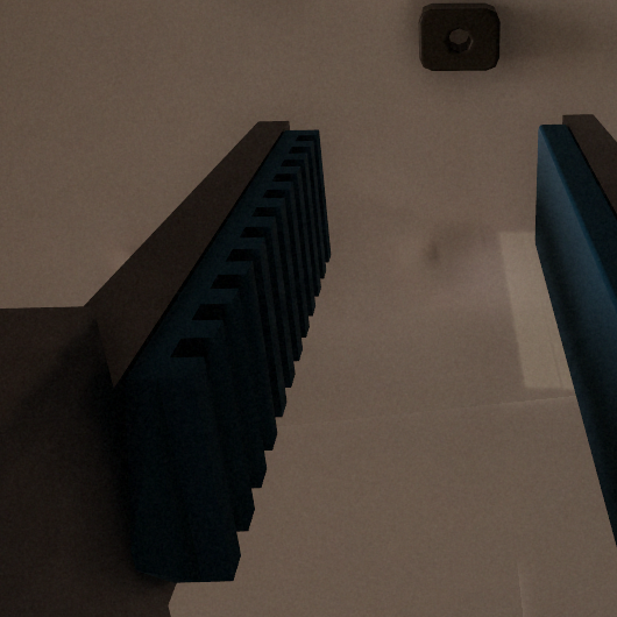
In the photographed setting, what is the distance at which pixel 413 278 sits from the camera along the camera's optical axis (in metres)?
0.14

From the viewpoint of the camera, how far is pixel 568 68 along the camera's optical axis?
11.0 cm

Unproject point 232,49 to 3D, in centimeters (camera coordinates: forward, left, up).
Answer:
(11.9, 1.2, 4.3)

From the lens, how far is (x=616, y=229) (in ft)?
0.17

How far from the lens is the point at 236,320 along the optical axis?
5.2cm

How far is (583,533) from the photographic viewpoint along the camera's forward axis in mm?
164

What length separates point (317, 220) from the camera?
0.268 ft

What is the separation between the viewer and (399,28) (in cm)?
11.2

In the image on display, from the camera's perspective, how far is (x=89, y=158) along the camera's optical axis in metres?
0.13

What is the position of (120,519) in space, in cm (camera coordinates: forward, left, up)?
(4.5, 1.0, -1.1)

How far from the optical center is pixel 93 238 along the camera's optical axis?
142 millimetres
